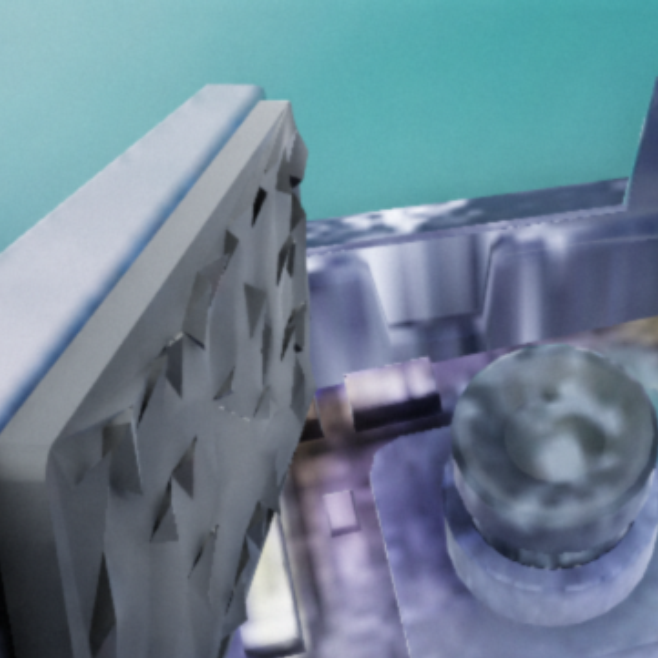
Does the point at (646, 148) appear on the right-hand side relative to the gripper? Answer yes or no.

yes

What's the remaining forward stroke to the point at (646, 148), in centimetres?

about 2.5 centimetres

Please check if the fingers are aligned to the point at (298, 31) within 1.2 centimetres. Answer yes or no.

no

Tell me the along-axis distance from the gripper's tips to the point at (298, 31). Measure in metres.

about 0.069 metres

